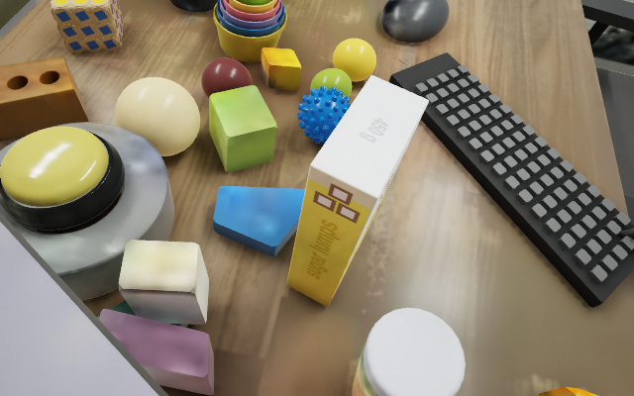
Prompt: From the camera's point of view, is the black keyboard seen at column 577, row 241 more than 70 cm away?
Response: no

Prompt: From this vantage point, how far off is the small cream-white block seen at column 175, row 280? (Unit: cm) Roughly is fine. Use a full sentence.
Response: Looking through the camera, the small cream-white block seen at column 175, row 280 is about 27 cm away.

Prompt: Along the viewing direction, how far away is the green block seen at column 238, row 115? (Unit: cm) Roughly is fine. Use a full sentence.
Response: In camera coordinates, the green block seen at column 238, row 115 has a depth of 39 cm.

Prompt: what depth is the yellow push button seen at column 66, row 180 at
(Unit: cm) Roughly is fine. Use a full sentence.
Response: The yellow push button seen at column 66, row 180 lies at roughly 29 cm from the camera.

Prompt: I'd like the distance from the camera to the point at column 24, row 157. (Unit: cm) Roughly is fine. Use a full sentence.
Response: The distance between the camera and the point at column 24, row 157 comes out to 29 cm.

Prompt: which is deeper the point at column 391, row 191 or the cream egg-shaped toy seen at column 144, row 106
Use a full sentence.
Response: Looking at the point at column 391, row 191 and the cream egg-shaped toy seen at column 144, row 106, the one further back is the point at column 391, row 191.

